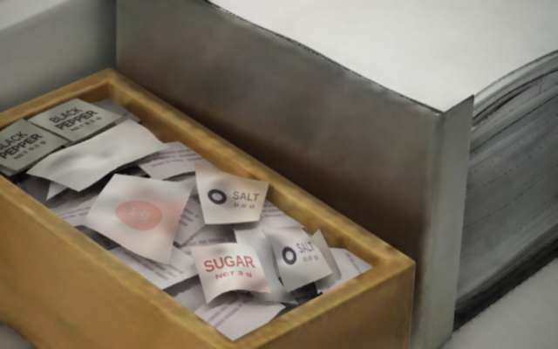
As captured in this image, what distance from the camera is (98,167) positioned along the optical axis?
2.798 ft

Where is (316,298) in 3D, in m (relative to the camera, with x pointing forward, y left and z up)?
(0.791, -0.013, -0.044)

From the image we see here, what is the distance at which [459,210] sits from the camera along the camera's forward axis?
839mm

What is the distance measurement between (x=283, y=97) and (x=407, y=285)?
0.301ft

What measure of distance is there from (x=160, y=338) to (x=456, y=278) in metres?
0.13

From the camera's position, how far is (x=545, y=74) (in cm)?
86.1

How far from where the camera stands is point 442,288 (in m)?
0.85

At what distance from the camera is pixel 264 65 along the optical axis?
0.85m

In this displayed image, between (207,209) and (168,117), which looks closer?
(207,209)

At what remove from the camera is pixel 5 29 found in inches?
34.39

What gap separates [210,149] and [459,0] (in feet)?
0.38

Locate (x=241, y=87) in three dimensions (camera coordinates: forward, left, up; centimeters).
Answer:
(86.8, 1.5, 3.4)

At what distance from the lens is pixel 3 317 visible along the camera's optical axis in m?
0.87

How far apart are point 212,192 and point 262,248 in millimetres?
33

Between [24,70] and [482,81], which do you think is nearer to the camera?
[482,81]

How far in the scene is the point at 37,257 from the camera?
0.83 m

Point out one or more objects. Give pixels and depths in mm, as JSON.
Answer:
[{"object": "sugar packet", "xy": [227, 273], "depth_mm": 796}, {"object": "salt packet", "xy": [240, 203], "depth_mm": 836}, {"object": "pepper packet", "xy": [76, 114], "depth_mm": 884}, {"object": "white packet", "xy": [90, 169], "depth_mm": 851}]
